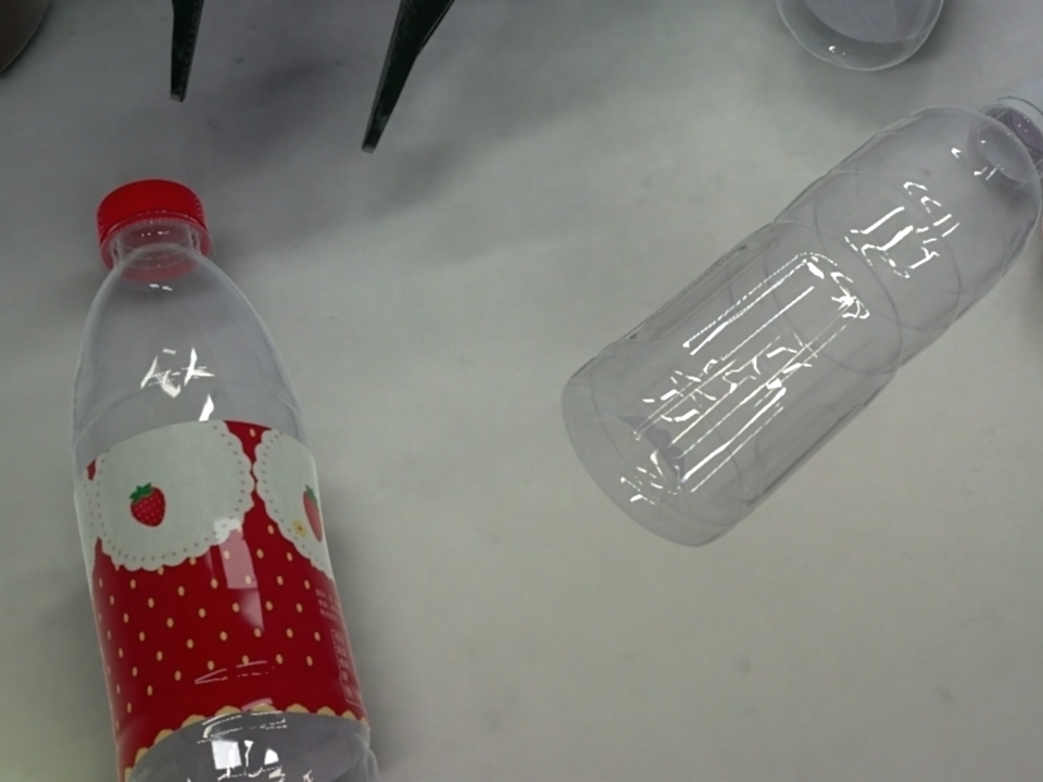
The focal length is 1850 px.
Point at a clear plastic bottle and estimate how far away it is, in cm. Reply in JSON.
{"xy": [162, 340], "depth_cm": 50.6}
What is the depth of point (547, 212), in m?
0.63
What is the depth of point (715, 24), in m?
0.69
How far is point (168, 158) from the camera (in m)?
0.62
